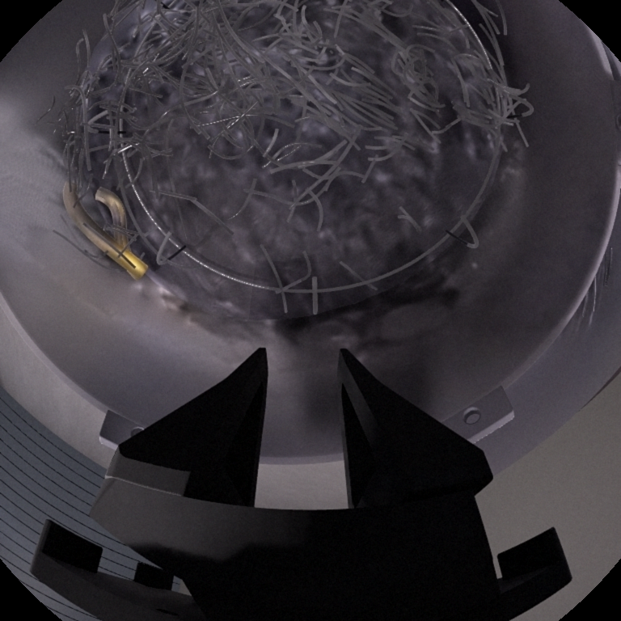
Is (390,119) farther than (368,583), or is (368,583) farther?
(390,119)

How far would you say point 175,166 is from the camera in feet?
0.469

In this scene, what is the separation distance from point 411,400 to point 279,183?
162 mm

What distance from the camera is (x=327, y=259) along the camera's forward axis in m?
0.189

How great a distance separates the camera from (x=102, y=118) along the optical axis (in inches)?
4.53

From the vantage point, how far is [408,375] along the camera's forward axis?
0.179 meters

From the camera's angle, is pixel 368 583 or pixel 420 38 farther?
pixel 420 38

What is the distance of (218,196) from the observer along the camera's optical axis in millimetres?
155

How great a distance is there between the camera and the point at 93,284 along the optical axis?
0.155m

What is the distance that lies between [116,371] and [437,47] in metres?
0.305

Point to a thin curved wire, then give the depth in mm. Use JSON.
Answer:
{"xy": [458, 225], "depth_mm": 157}

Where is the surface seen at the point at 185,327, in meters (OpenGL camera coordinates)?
(-0.098, -0.013, -0.200)

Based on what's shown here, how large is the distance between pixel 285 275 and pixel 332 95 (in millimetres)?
125

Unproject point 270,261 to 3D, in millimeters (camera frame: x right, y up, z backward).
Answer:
(-24, 29, -158)

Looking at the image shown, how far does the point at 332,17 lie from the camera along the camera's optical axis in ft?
0.321

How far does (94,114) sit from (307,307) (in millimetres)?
228

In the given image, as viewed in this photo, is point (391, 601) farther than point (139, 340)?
No

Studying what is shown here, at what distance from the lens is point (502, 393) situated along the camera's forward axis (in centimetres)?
13.6
